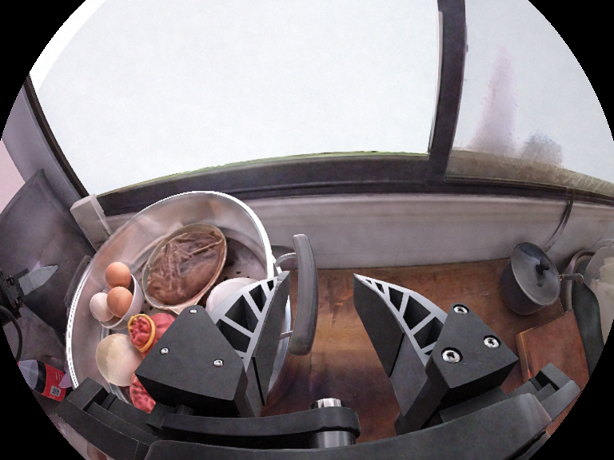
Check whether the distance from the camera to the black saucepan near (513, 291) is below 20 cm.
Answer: No.
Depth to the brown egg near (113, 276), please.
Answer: 23.4 cm.
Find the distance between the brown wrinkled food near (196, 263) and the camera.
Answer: 29.1 cm.
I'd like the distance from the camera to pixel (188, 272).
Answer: 27.7 cm.
